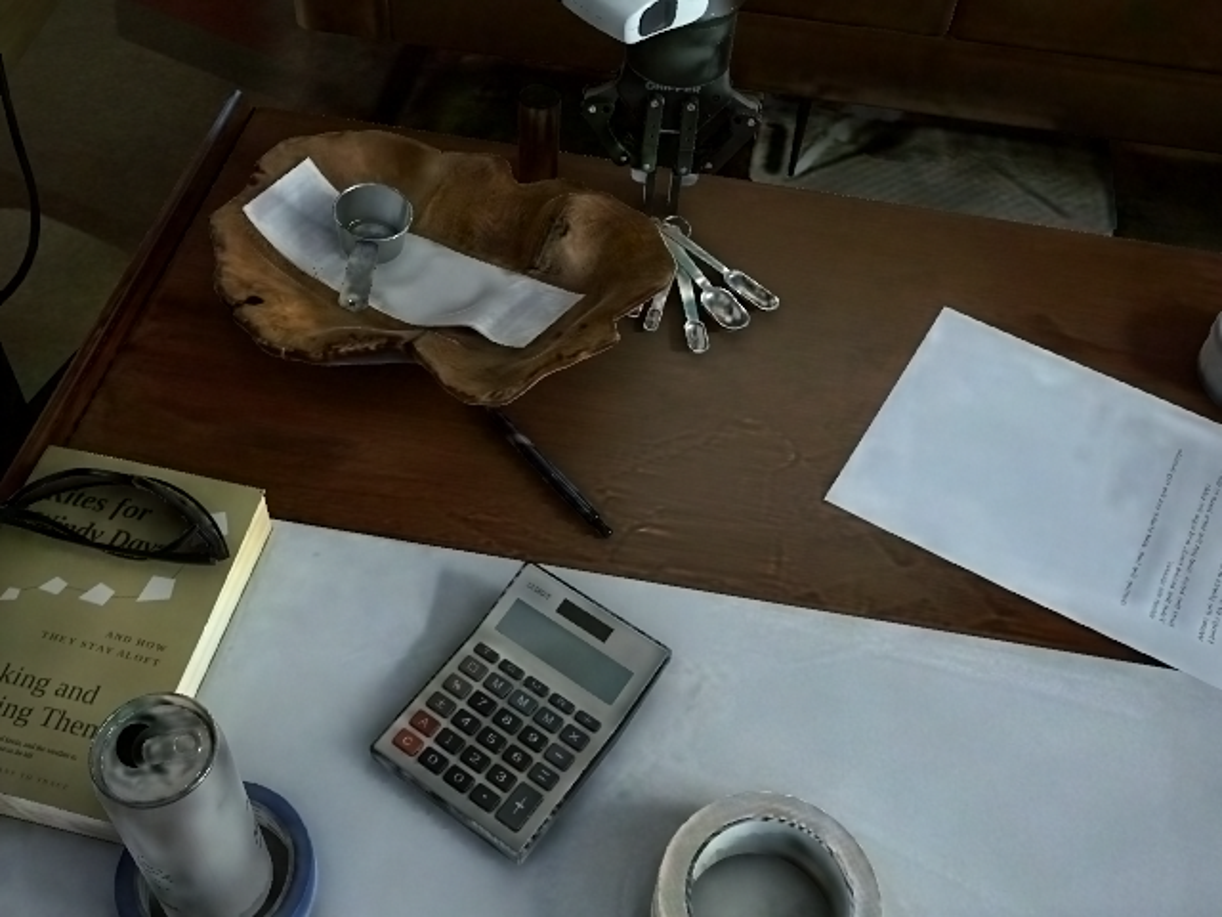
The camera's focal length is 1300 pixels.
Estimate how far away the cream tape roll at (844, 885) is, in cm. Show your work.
True span ~ 10.0 cm
Edge pixels: (664, 853), (864, 853)
Span in pixels = 864 - 664 = 200 px
Distance from the camera = focal length * true span / span in pixels = 1300 * 10.0 / 200 = 65.0 cm
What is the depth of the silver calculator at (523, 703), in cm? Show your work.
True span ~ 14.4 cm
Edge pixels: (441, 809), (601, 605)
Span in pixels = sqrt((601 - 441)**2 + (809 - 605)**2) = 259 px
Distance from the camera = focal length * true span / span in pixels = 1300 * 14.4 / 259 = 72.3 cm
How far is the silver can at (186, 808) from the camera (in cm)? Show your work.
True span ~ 5.4 cm
Edge pixels: (120, 835), (243, 787)
Span in pixels = sqrt((243 - 120)**2 + (835 - 787)**2) = 132 px
Distance from the camera = focal length * true span / span in pixels = 1300 * 5.4 / 132 = 53.2 cm
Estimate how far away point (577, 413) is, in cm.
87.5
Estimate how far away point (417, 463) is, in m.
0.840
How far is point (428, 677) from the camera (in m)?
0.741
